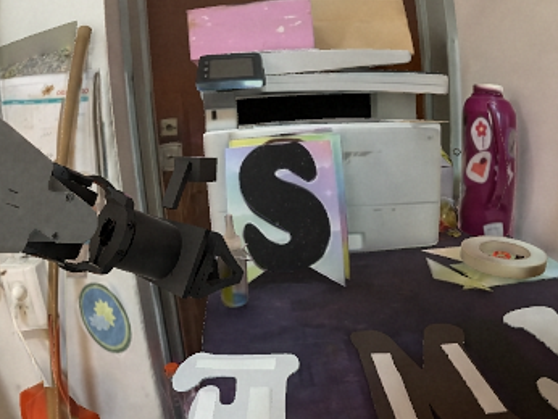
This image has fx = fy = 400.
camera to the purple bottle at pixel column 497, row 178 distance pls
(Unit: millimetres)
roughly 637 mm
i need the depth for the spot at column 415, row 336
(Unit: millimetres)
roughly 384 mm
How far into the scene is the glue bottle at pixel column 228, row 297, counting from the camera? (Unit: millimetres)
roughly 446 mm
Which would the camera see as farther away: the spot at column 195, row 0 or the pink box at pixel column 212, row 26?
the spot at column 195, row 0
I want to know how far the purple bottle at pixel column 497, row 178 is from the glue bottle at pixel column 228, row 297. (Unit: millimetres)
roughly 506 mm
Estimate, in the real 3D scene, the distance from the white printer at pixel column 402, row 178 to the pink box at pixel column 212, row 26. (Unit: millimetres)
roughly 395 mm
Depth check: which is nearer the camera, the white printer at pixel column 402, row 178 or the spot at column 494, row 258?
the spot at column 494, row 258
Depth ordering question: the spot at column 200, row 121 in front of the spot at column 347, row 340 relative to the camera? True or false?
false
